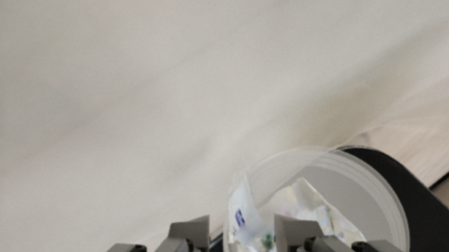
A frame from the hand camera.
[request] Would you say pixel <436, 239> is left or right of the gripper?
[reply] right
[request] What's the z-distance of pixel <436, 239> from the camera? I need it in centimeters. Roughly is fine.
[reply] about 43 centimetres
[request] For the next grasp on pixel <412, 222>, shift left or shift right?
[reply] right
[request] Can you tell how far pixel <412, 222> is from the camera? I need it in centimeters. Roughly is fine.
[reply] about 43 centimetres
[request] How far ahead, along the approach direction, is pixel <233, 224> from the gripper fingers? I need it in centimeters. Roughly is fine.
[reply] about 5 centimetres
